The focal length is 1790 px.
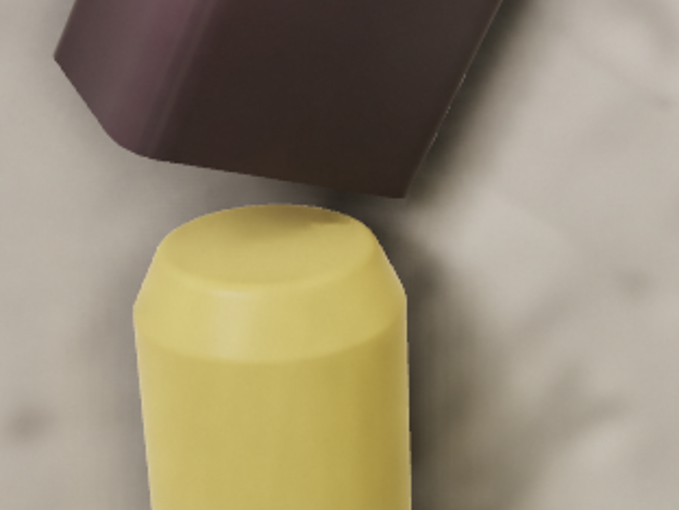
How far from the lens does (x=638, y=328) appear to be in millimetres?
93

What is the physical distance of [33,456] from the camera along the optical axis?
0.095 m

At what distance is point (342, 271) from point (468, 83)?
0.043 feet

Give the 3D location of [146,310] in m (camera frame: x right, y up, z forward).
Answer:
(-0.009, -0.003, 0.082)

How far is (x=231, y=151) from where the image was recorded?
0.258 feet

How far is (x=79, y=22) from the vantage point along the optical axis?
0.081 meters

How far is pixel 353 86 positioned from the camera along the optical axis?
0.080 m

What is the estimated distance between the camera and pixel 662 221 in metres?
0.090

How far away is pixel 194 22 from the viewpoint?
0.243 feet

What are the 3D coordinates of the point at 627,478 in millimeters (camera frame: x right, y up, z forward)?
(16, -12, 96)

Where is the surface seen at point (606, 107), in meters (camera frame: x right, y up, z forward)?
(0.013, 0.007, 0.088)

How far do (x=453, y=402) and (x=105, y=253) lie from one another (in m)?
0.020

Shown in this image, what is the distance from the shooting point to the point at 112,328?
0.092m

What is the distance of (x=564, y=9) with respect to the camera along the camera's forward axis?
3.39 inches
